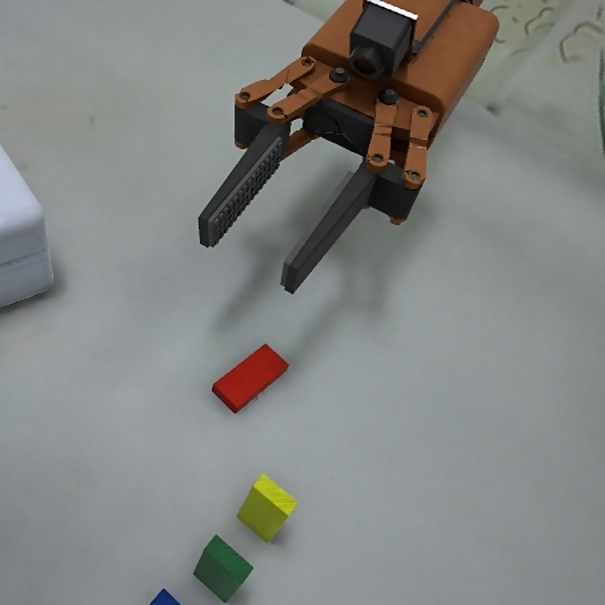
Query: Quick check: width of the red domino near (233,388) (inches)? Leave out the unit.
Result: 0.8
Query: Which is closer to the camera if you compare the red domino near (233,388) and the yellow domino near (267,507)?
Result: yellow domino
